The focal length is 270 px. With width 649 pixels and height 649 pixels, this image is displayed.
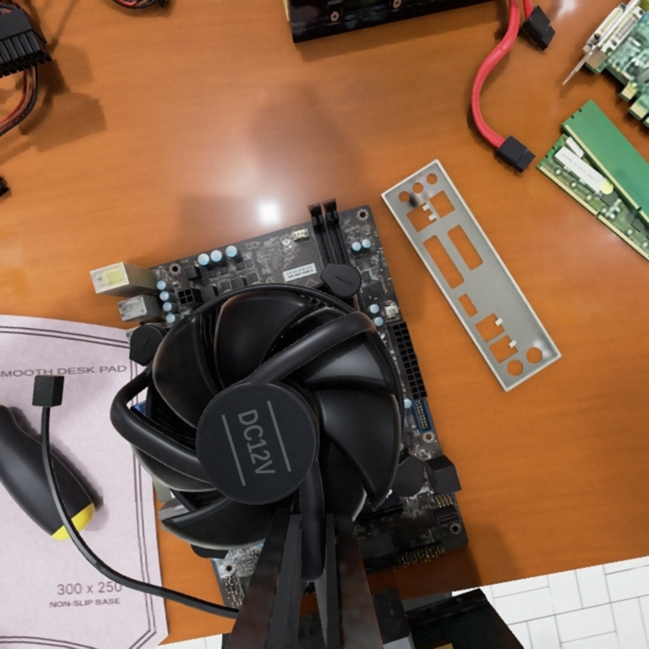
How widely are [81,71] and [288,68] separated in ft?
0.467

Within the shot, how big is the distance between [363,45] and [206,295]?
204 millimetres

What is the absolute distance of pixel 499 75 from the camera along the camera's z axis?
192 millimetres

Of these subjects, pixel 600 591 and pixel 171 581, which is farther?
pixel 600 591

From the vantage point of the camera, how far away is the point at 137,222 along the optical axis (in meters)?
0.189

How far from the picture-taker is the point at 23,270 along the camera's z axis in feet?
0.618

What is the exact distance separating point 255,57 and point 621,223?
27.9cm

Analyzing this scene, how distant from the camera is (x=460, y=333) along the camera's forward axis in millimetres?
192

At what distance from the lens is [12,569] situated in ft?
0.611

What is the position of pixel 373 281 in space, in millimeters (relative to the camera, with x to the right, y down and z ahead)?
(33, -29, 187)

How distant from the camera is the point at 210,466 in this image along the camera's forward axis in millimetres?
71

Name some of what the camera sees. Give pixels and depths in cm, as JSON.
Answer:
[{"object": "black cpu cooler", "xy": [289, 393], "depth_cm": 7.1}, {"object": "red sata cable", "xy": [507, 154], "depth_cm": 18.5}, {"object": "green ram stick", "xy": [559, 163], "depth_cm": 19.0}]

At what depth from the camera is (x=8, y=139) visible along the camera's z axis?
0.188m

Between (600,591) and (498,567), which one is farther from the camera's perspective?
(600,591)

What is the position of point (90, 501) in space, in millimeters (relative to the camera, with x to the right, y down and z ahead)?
(-153, 116, 179)

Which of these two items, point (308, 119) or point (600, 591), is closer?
point (308, 119)

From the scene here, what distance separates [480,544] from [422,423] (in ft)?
0.322

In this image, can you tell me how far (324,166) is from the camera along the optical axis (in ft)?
0.626
